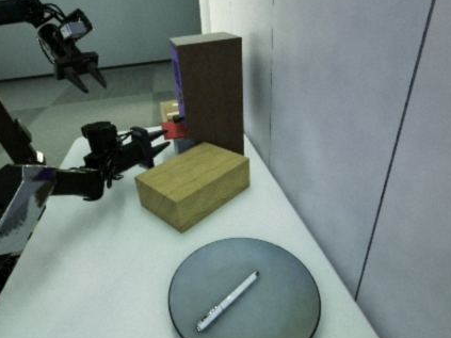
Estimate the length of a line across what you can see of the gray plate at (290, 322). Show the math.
Physical size ≈ 21.9 cm
Opposite edges: (168, 303), (320, 303)
Apparent size = 320 - 168 = 152 px
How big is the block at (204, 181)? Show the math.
Physical size ≈ 25.5 cm
Opposite edges: (148, 210), (249, 160)
Apparent size = √((249 - 148)² + (210 - 160)²) = 113 px
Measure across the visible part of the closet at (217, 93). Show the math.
Physical size ≈ 17.0 cm
Opposite edges: (177, 95), (243, 93)
Apparent size = √((243 - 177)² + (95 - 93)²) = 66 px
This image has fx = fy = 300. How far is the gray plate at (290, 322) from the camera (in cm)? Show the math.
Distance from the camera = focal length × physical size / apparent size = 300 × 21.9 / 152 = 43.2 cm
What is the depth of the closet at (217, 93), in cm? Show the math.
Distance from the camera = focal length × physical size / apparent size = 300 × 17.0 / 66 = 77.3 cm
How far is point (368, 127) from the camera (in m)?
0.356
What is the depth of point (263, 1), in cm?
64.5
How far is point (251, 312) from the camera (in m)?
0.439
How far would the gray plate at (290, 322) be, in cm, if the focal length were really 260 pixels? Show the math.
Distance from the camera = focal length × physical size / apparent size = 260 × 21.9 / 152 = 37.5 cm
